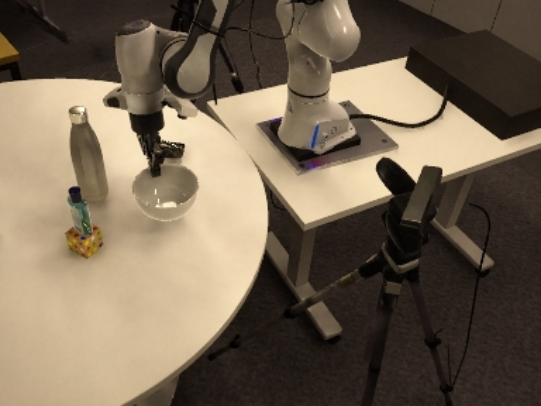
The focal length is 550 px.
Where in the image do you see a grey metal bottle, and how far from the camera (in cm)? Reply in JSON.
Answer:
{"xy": [83, 162], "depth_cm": 125.1}

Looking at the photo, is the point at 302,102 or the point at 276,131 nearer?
the point at 302,102

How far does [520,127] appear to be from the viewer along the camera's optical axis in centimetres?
166.2

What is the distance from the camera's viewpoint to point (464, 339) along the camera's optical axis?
2.008 meters

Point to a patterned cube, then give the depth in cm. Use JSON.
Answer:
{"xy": [93, 241], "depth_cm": 121.1}

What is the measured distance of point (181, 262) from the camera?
4.024 ft

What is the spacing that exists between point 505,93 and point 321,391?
110.7 cm

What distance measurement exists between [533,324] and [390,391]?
65.3cm

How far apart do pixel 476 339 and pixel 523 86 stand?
0.903m

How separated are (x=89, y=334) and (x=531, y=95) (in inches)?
56.57

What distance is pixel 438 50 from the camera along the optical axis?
6.177 ft

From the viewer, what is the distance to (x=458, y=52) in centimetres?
187.6

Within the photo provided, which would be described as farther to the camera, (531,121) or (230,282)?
(531,121)

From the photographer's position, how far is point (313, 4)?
1236mm

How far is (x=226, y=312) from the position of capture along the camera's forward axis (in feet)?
3.729

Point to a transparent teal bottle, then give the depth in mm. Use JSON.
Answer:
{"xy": [79, 220], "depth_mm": 1163}

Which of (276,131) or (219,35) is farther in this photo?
(276,131)

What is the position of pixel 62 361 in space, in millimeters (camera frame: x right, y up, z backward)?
(-389, -296, -1031)

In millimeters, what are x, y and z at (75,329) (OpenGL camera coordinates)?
(-384, -248, -1084)

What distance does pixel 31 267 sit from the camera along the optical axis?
3.906ft

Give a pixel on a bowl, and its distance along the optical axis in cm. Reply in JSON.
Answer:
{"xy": [158, 193], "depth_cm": 132.9}
